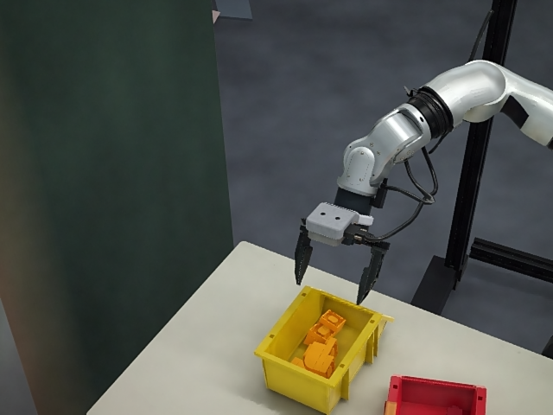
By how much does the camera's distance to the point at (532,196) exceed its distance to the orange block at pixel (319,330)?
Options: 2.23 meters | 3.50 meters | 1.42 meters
1.42 meters
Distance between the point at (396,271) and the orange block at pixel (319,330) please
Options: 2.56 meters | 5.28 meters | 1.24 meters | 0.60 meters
1.24 meters
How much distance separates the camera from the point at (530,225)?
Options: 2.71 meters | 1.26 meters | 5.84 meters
2.71 meters
